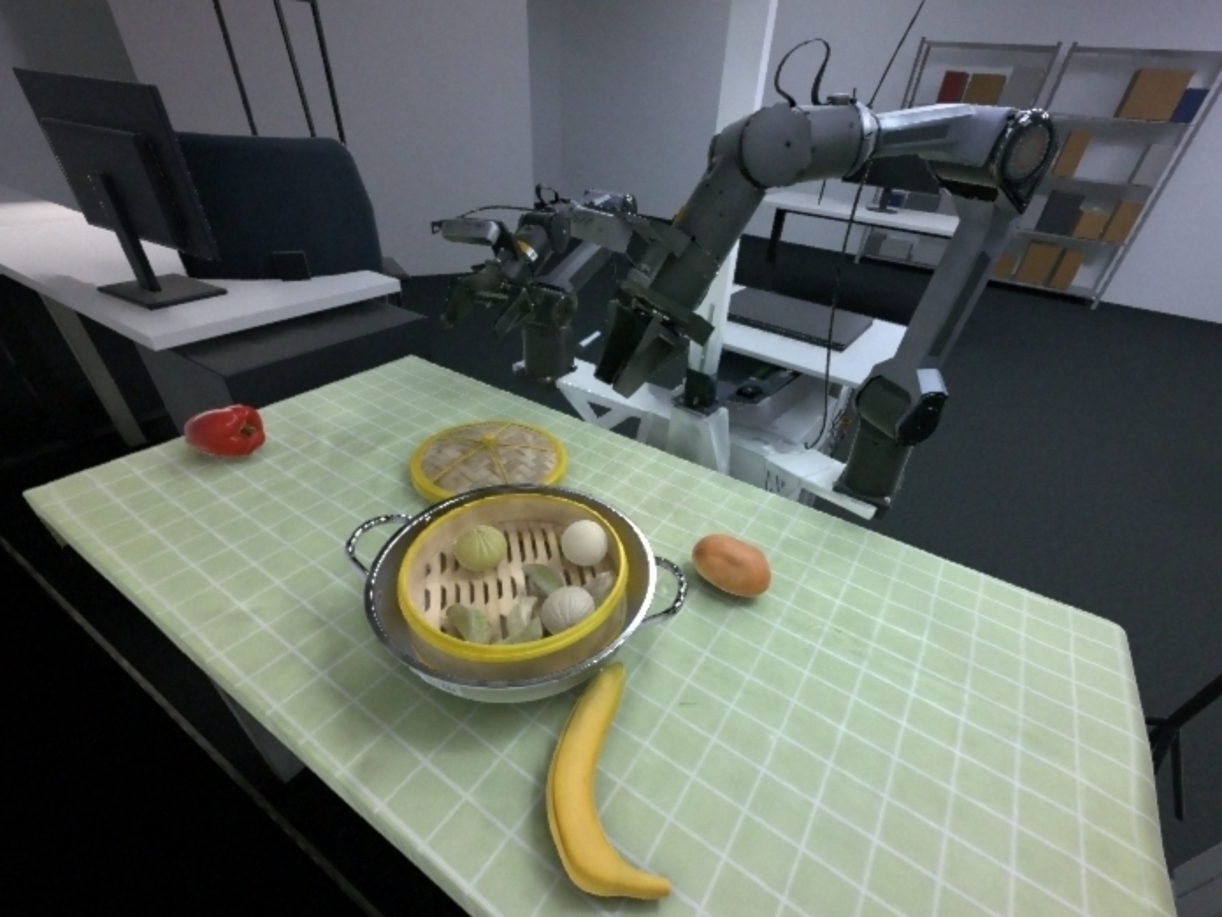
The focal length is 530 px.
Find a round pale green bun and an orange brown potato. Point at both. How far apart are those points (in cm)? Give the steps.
Round pale green bun: pixel (481, 541), depth ~ 53.9 cm
Orange brown potato: pixel (731, 566), depth ~ 58.3 cm
Difference in the image plane ~ 26.4 cm
Depth difference = 58.3 - 53.9 = 4.4 cm
Straight-line distance = sqrt(difference in the image plane**2 + depth difference**2) = sqrt(26.4**2 + 4.4**2) = 26.8 cm
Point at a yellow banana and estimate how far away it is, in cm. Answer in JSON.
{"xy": [582, 849], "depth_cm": 36.6}
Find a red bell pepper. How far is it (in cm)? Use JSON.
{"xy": [206, 427], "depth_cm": 70.9}
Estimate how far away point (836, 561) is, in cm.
67.6
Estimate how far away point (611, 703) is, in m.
0.46
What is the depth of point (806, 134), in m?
0.43
